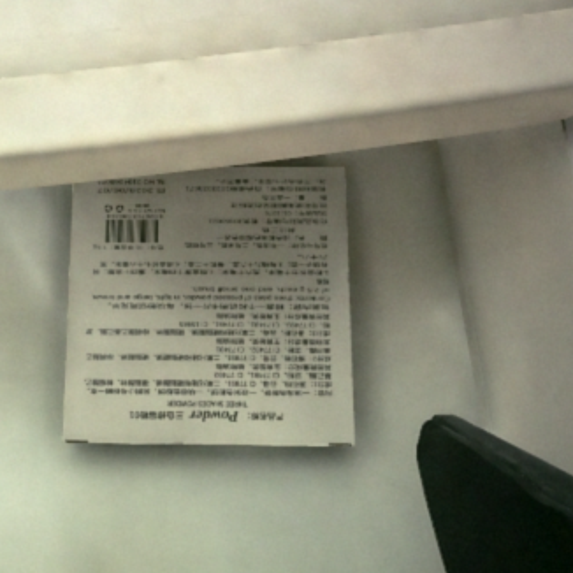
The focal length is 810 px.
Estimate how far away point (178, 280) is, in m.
0.223
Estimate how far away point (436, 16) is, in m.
0.169
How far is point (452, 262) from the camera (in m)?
0.237
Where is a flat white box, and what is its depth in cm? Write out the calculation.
Position in the image: (217, 322)
Edge pixels: (68, 306), (349, 306)
Apparent size = 349 - 68 = 281 px
Actual size ≈ 7.7 cm
Depth = focal length * actual size / apparent size = 810 * 7.7 / 281 = 22.2 cm
